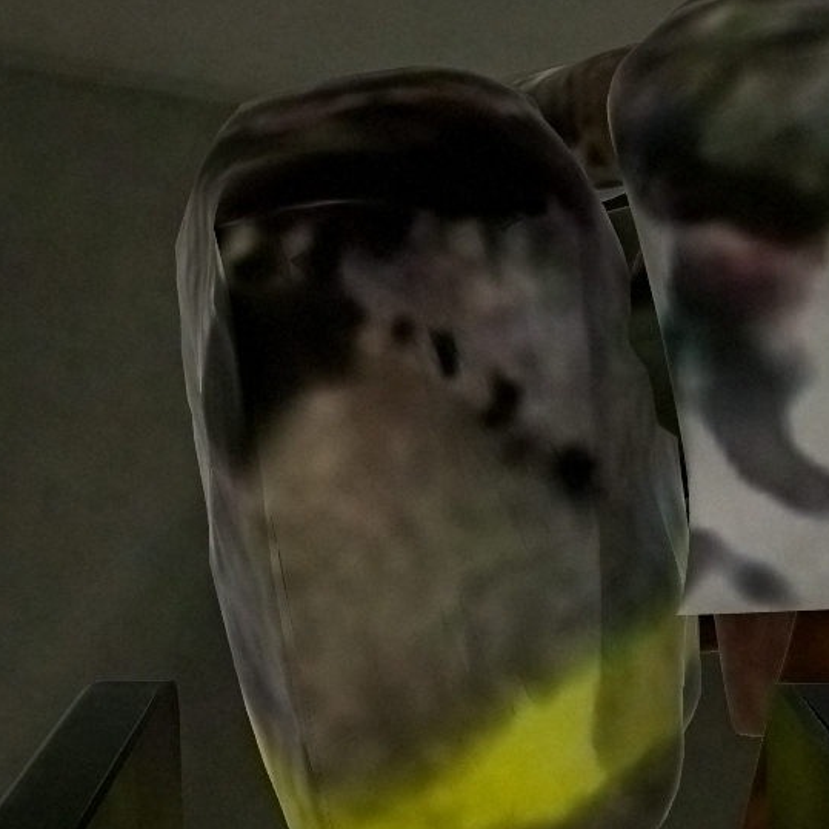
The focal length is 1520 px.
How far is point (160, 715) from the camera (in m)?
0.110
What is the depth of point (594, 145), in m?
0.185
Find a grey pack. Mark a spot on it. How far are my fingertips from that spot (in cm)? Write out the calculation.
Where the fingertips would meet: pixel (471, 794), depth ≈ 12.1 cm
Grey pack: pixel (403, 472), depth ≈ 12.7 cm
Forward = object depth − fingertip depth = 12.7 − 12.1 = 0.6 cm
Right of the fingertips ≈ -0.5 cm
Down from the fingertips ≈ -2.5 cm
Total distance = √(forward² + right² + down²) = √(0.6² + (-0.5)² + (-2.5)²) = 2.6 cm
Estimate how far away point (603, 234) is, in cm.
14.4
